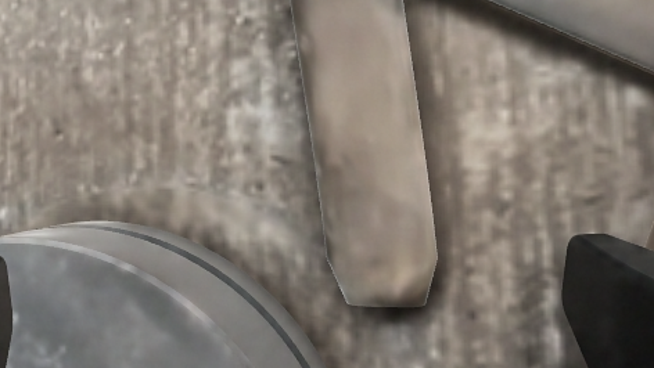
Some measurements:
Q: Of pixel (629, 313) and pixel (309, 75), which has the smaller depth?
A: pixel (629, 313)
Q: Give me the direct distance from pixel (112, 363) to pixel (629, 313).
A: 17.8 centimeters
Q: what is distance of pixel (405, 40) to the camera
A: 26.8 centimeters
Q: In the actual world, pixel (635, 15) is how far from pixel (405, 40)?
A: 6.7 centimeters
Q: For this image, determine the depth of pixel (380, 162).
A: 27.1 centimeters
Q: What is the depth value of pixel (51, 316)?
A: 25.0 centimeters
